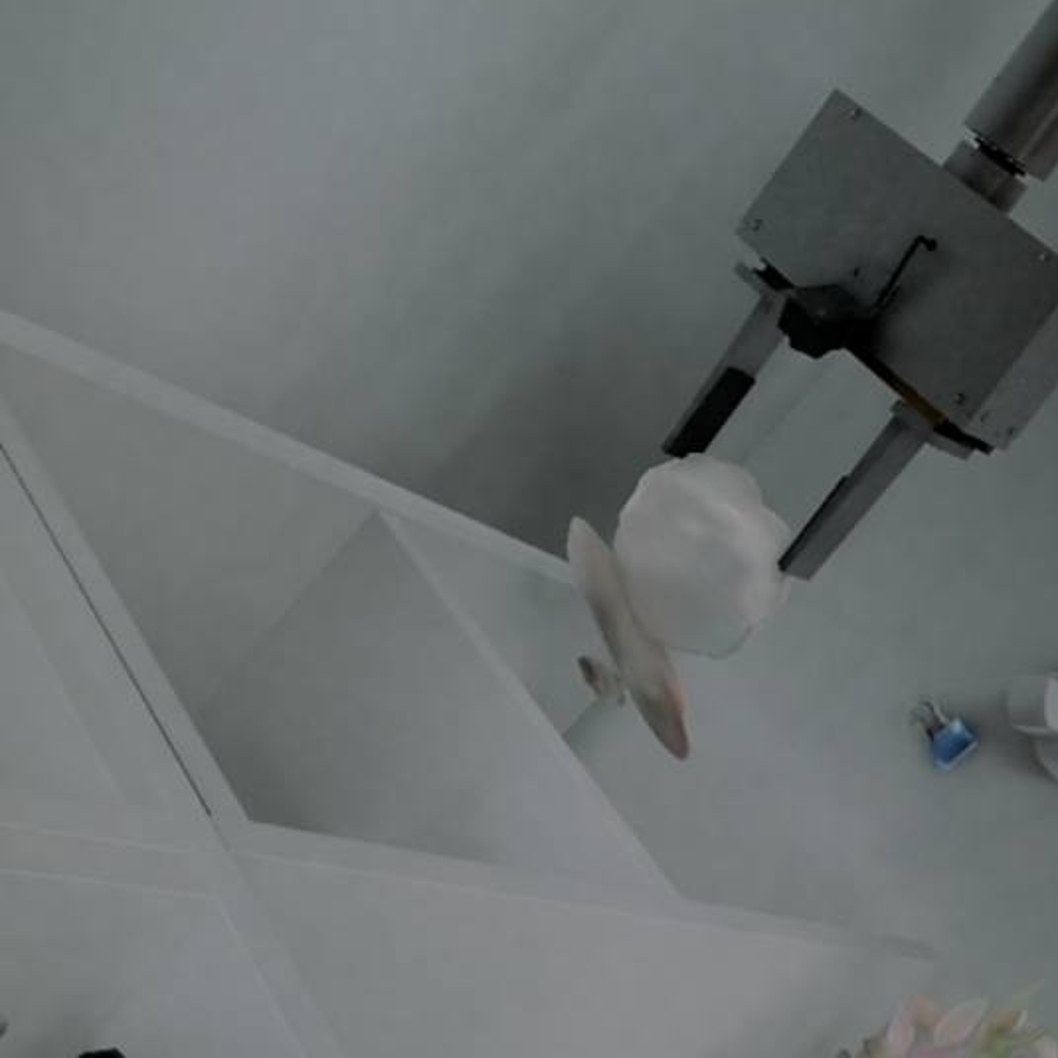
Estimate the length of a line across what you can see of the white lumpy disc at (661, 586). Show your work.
Physical span: about 12.9 cm
Edge pixels: (597, 695), (735, 464)
Span in pixels = sqrt((735 - 597)^2 + (695 - 464)^2) = 269 px
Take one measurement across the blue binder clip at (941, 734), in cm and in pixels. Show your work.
Physical span: about 4.0 cm
Edge pixels: (913, 700), (961, 757)
Span in pixels = sqrt((961 - 913)^2 + (757 - 700)^2) = 75 px
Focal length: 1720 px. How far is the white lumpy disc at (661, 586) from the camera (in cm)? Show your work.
Distance from the camera = focal length * physical span / span in pixels = 1720 * 12.9 / 269 = 82.5 cm
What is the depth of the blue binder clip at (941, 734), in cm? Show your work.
Distance from the camera = focal length * physical span / span in pixels = 1720 * 4.0 / 75 = 91.7 cm
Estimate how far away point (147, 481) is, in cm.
72.6
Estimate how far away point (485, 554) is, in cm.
89.1
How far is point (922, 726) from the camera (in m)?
0.915
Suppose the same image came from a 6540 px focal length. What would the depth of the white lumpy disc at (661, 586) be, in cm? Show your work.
Distance from the camera = focal length * physical span / span in pixels = 6540 * 12.9 / 269 = 313.6 cm
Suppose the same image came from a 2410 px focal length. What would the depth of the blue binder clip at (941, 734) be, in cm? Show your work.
Distance from the camera = focal length * physical span / span in pixels = 2410 * 4.0 / 75 = 128.5 cm
